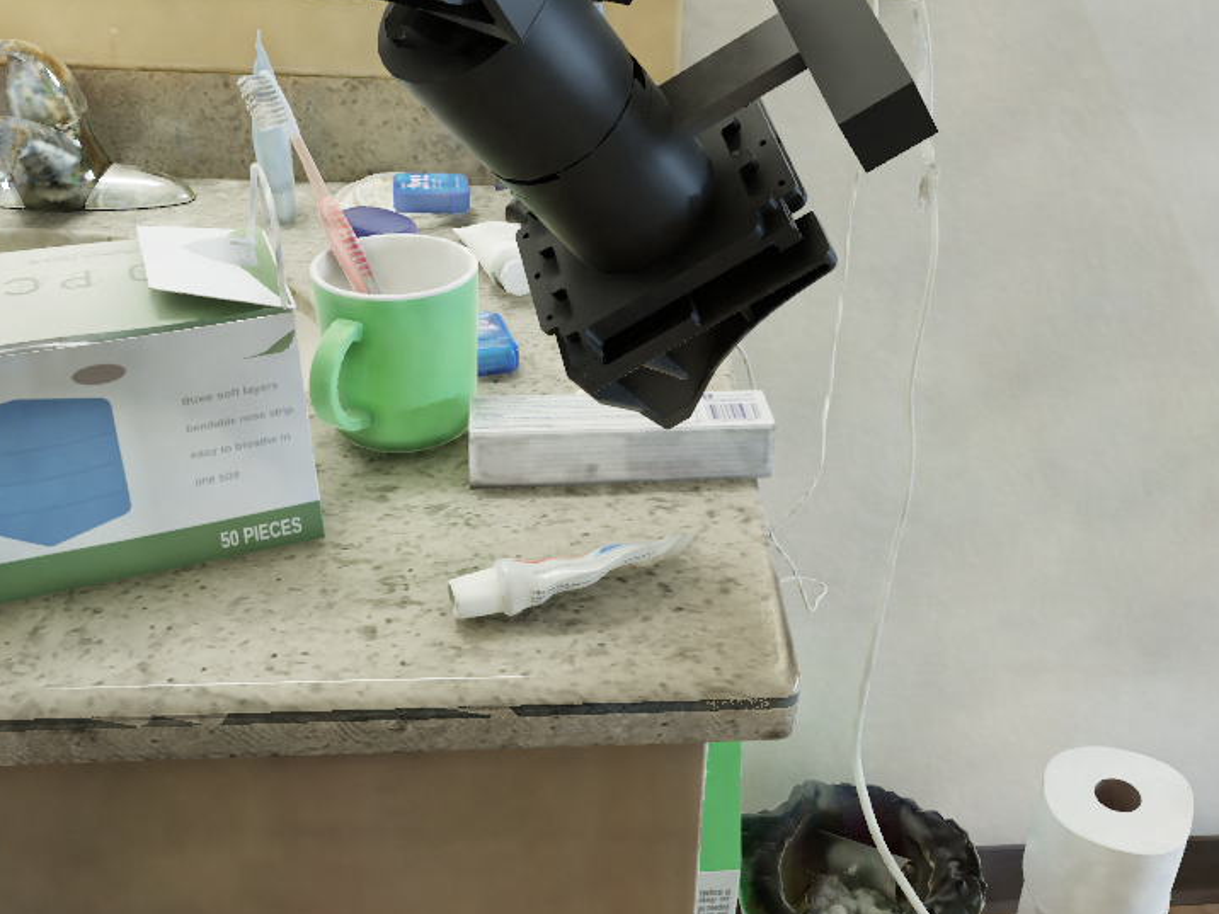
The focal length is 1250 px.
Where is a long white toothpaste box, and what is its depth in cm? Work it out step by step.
Pixel: (513, 429)
Edge pixels: (468, 443), (774, 432)
Apparent size = sqrt((774 - 468)^2 + (443 - 432)^2) = 306 px
True size: about 14.2 cm
Distance from the camera = focal length * true size / apparent size = 1250 * 14.2 / 306 = 58.0 cm
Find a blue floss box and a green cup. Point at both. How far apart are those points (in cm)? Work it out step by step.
Blue floss box: pixel (406, 184), depth: about 85.7 cm
Green cup: pixel (392, 346), depth: about 56.7 cm
Offset across the image: about 14.2 cm
Depth offset = 85.7 - 56.7 = 29.0 cm
Total distance = sqrt(offset across the image^2 + depth offset^2) = sqrt(14.2^2 + 29.0^2) = 32.3 cm
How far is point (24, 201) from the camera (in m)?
0.835
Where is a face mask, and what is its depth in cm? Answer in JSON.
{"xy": [234, 245], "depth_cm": 51.6}
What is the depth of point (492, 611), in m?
0.491
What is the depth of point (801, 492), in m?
1.126
